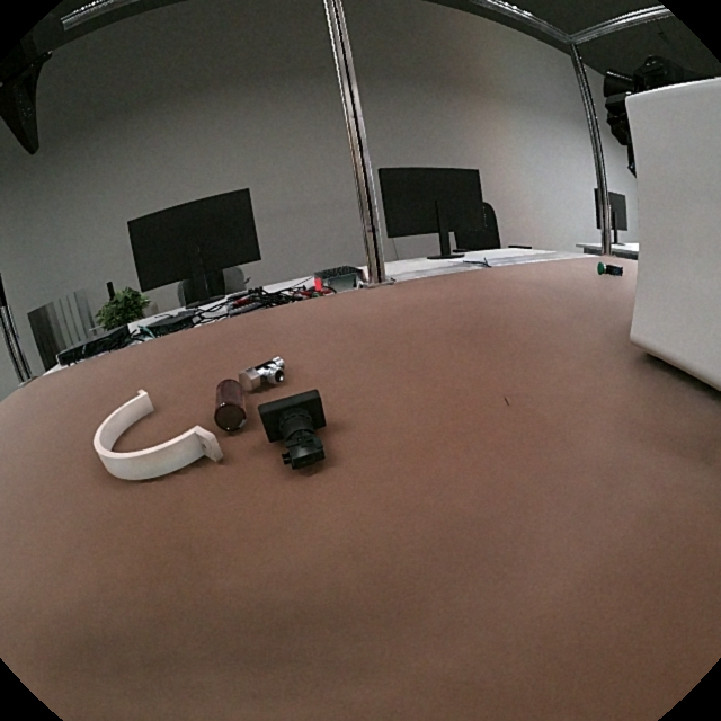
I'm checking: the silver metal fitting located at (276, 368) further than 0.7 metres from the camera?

no

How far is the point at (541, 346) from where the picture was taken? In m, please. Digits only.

0.351

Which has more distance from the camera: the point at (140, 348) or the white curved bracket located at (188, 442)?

point at (140, 348)

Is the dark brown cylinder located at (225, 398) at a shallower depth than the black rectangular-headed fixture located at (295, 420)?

no

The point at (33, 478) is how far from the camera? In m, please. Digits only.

0.208

